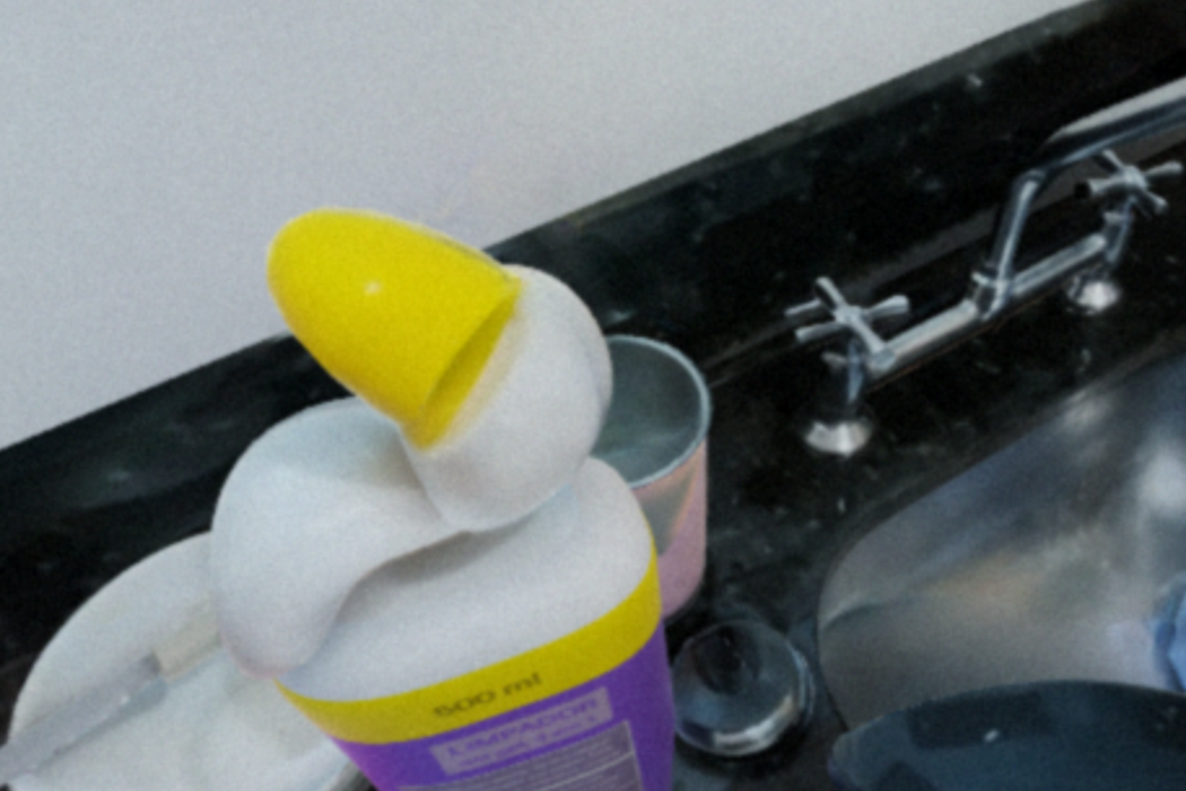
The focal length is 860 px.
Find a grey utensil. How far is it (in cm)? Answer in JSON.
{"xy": [71, 724], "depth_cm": 29.0}
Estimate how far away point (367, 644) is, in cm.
17.9
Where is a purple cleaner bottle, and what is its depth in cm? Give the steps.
Location: (434, 553)
Edges: (226, 647), (653, 545)
Size in pixels = √((653 − 226)² + (647 − 545)²) = 439 px
Real size ≈ 8.8 cm
Depth = focal length × real size / size in pixels = 860 × 8.8 / 439 = 17.2 cm
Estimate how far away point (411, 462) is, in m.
0.173
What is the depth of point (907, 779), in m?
0.270
